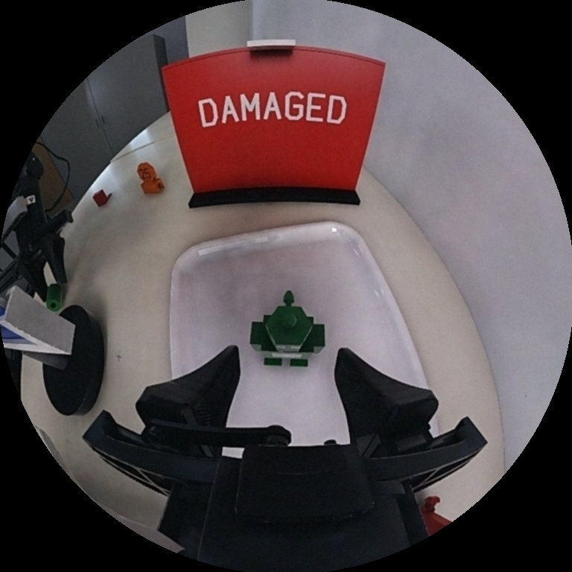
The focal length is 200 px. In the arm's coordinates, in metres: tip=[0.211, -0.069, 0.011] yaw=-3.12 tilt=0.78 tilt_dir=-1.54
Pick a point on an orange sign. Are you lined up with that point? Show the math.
Orange sign: pixel (146, 175)
Going straight down, the gripper lands at: (287, 365)
Offset right in the image ≈ -0.240 m
Offset up in the image ≈ 0.251 m
Image right, in the arm's axes = (cos(yaw), sin(yaw)) = (cos(-3.12), sin(-3.12)) = (-1.000, -0.022)
Image up, in the arm's axes = (-sin(yaw), cos(yaw)) = (0.022, -1.000)
Move = offset right × image right + offset up × image up = -0.240 × (-1.000, -0.022) + 0.251 × (0.022, -1.000) = (0.246, -0.246) m
Goal = tip + move = (0.211, -0.069) + (0.246, -0.246) = (0.457, -0.315) m
Length of the move = √(0.246² + (-0.246)²) = 0.348 m
Lined up (within 0.02 m)? 0.348 ≥ 0.02, so no
